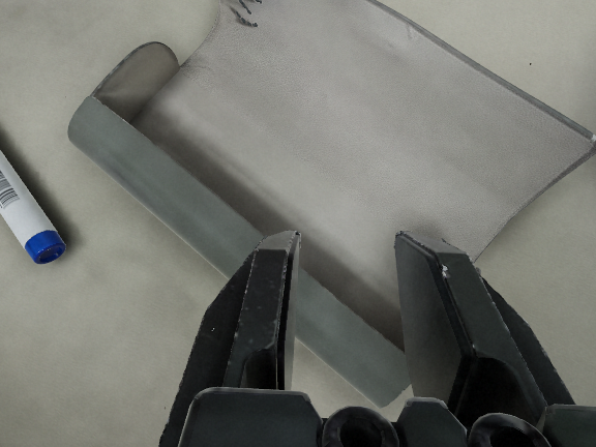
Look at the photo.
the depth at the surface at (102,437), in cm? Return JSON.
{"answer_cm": 15.6}
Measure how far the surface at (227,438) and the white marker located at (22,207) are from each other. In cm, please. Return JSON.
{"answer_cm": 17.3}
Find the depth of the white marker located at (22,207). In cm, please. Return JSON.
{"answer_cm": 16.6}
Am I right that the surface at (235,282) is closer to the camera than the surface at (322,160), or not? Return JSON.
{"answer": true}
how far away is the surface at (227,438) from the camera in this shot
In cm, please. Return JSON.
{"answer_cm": 3.0}
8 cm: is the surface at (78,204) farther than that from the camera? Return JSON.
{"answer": true}
